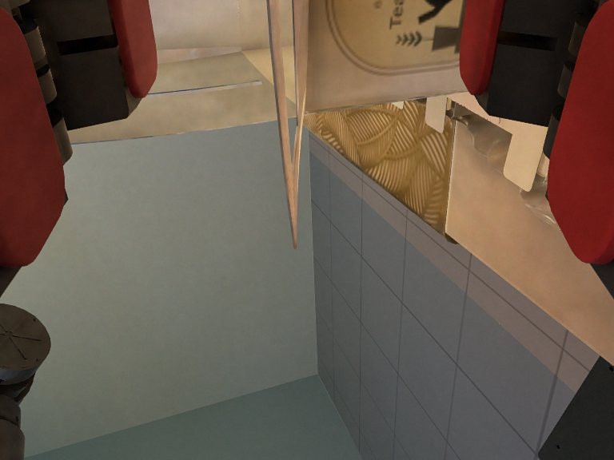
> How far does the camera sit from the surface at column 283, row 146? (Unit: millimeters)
105
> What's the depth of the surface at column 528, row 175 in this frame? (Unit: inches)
9.5
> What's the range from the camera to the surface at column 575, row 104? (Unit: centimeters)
8.1
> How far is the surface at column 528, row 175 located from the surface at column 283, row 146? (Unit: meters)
0.174
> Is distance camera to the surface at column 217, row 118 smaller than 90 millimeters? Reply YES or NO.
NO
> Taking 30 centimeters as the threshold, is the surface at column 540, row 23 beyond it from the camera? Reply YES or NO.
NO
